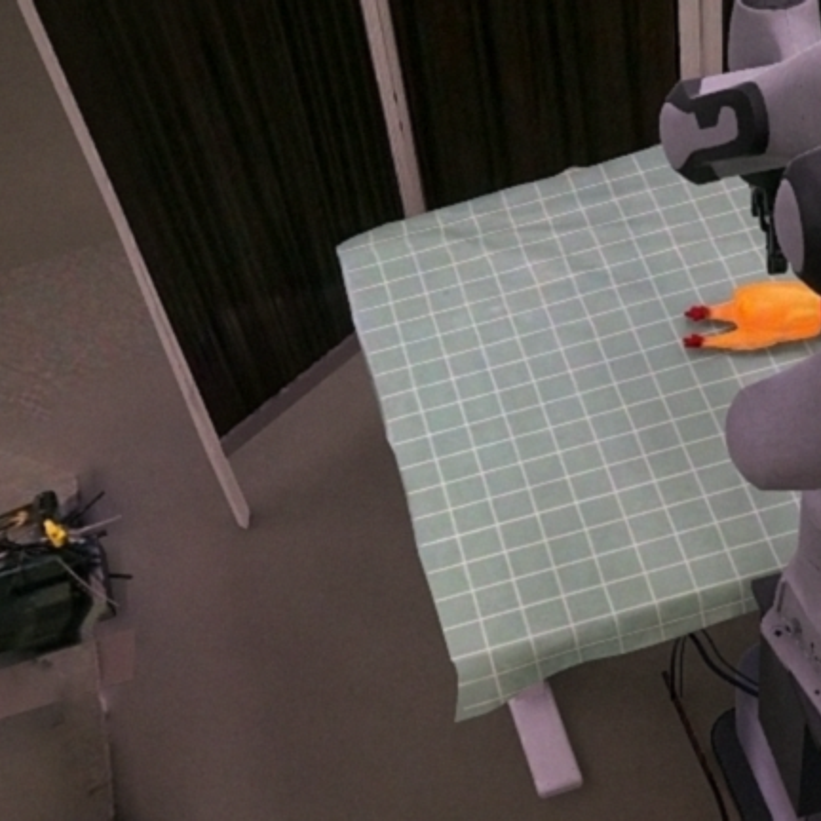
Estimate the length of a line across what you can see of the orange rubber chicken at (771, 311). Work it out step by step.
Physical span ≈ 7.2 cm
Edges: (765, 283), (778, 341)
Span in pixels = √((778 − 765)² + (341 − 283)²) = 59 px
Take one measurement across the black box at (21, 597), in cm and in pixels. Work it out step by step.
Physical span ≈ 15.1 cm
Edges: (10, 562), (35, 642)
Span in pixels = √((35 − 10)² + (642 − 562)²) = 84 px
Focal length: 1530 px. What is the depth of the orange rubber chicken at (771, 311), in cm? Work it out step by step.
Distance from the camera = focal length × physical span ÷ span in pixels = 1530 × 7.2 ÷ 59 = 186.7 cm
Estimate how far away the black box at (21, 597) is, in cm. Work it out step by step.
Distance from the camera = focal length × physical span ÷ span in pixels = 1530 × 15.1 ÷ 84 = 275.0 cm
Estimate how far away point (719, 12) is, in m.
2.196
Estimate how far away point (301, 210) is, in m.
2.426
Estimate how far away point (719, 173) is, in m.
1.435
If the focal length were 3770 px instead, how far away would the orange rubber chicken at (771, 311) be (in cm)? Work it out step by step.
Distance from the camera = focal length × physical span ÷ span in pixels = 3770 × 7.2 ÷ 59 = 460.1 cm
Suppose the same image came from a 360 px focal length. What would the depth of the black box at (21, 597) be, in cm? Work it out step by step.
Distance from the camera = focal length × physical span ÷ span in pixels = 360 × 15.1 ÷ 84 = 64.7 cm
